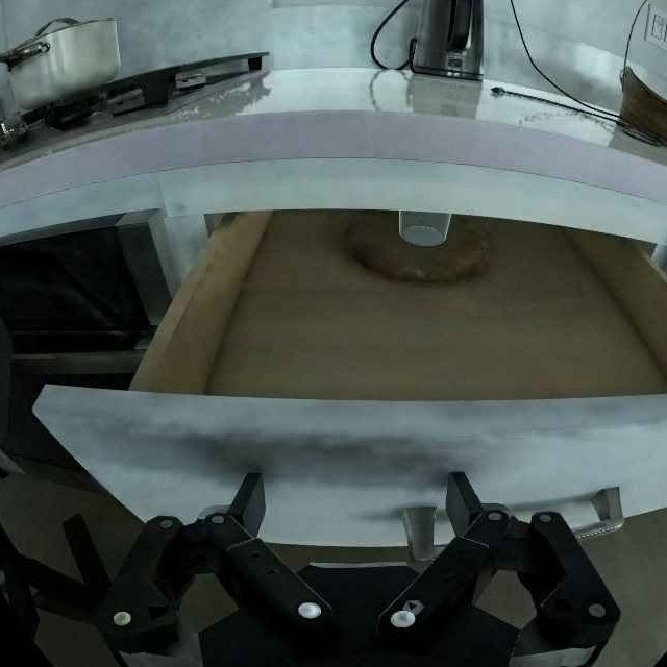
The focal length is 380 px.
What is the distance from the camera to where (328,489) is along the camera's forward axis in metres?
0.177

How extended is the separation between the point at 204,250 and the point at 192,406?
0.649 feet

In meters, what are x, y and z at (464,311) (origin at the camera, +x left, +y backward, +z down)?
(-0.128, -0.361, -0.023)

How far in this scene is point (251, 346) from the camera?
330mm

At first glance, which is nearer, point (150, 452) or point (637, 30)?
point (150, 452)

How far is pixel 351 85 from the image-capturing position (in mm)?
385

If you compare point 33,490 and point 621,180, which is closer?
point 621,180

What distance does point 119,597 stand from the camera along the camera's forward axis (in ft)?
0.251

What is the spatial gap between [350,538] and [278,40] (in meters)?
0.902

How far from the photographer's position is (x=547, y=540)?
10.0 cm

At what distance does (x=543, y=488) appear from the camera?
0.178m

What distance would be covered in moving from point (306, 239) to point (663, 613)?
1.323 m

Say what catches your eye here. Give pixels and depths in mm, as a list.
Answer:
- steel electric kettle [442,27]: 527 mm
- brown basket [651,117]: 410 mm
- stove grate [158,79]: 305 mm
- white saucepan [43,60]: 351 mm
- round brown disc [456,258]: 403 mm

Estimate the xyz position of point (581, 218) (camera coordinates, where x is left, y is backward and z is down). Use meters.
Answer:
(-0.248, -0.319, -0.119)

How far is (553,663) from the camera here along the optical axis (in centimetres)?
6.3

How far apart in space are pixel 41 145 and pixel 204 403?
15.61 inches

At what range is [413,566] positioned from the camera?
0.822 meters

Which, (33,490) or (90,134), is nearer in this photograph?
(90,134)
